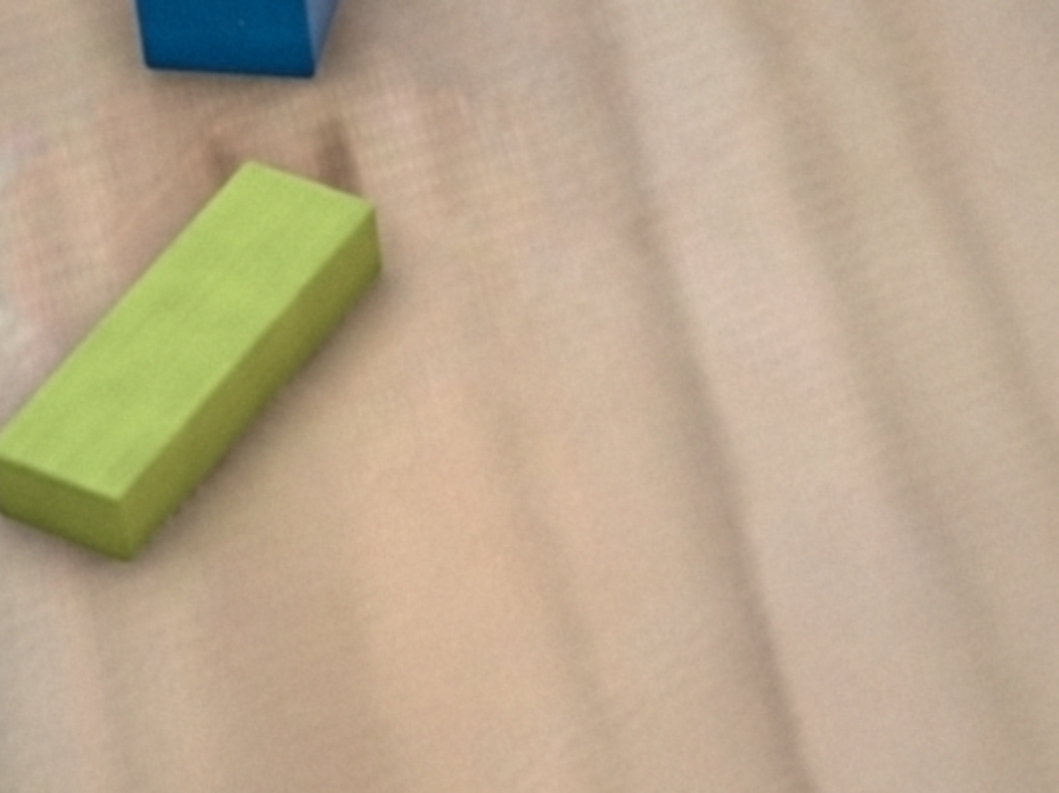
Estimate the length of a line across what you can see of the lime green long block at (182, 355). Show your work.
Actual size ≈ 2.8 cm
Endpoints: (119, 300), (254, 417)
Apparent size = √((254 − 119)² + (417 − 300)²) = 179 px
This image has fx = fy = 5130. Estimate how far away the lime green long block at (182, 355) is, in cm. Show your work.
Depth = focal length × actual size / apparent size = 5130 × 2.8 / 179 = 80.2 cm
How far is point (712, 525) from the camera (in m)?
0.784
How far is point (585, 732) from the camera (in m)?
0.755
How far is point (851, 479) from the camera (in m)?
0.789
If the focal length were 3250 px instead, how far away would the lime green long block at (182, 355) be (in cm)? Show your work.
Depth = focal length × actual size / apparent size = 3250 × 2.8 / 179 = 50.8 cm
